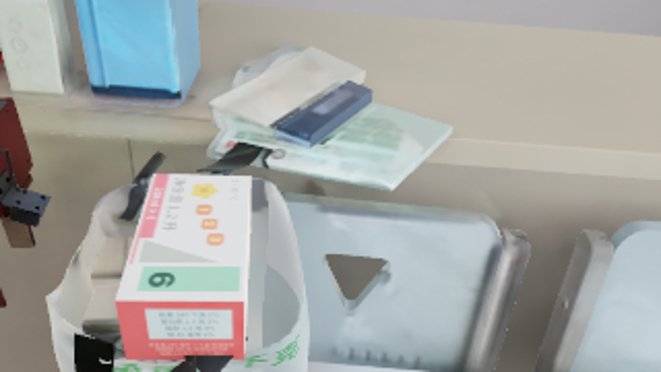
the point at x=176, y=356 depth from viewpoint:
40.0 cm.
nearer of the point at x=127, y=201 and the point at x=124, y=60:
The point at x=127, y=201.
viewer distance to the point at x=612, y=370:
74.1 cm.
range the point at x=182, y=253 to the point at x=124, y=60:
32.2 cm.
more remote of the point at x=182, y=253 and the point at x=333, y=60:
The point at x=333, y=60.
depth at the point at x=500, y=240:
62.9 cm.
